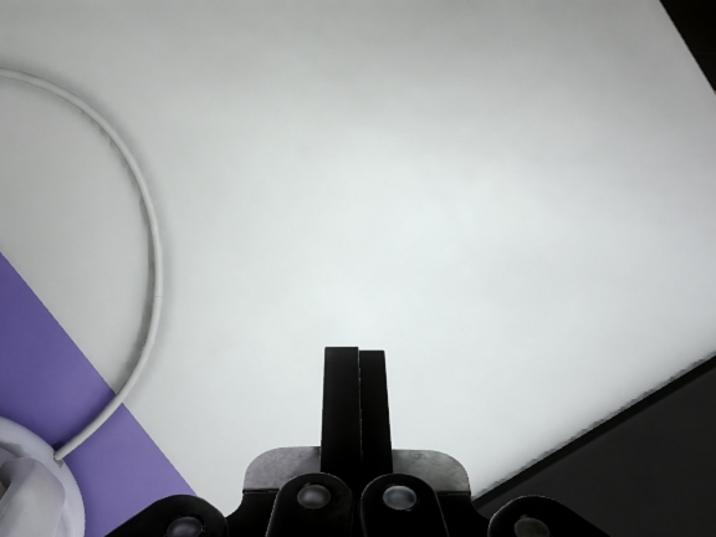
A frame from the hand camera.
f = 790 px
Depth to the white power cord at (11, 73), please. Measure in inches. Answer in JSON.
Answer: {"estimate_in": 15.9}
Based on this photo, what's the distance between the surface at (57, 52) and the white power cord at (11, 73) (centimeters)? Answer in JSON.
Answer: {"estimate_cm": 2.6}
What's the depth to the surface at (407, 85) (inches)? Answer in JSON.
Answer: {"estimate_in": 16.4}
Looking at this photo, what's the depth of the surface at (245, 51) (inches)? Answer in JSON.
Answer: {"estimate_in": 16.1}
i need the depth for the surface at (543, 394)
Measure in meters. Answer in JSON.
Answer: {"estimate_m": 0.468}
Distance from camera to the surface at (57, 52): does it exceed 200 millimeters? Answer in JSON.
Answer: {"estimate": true}
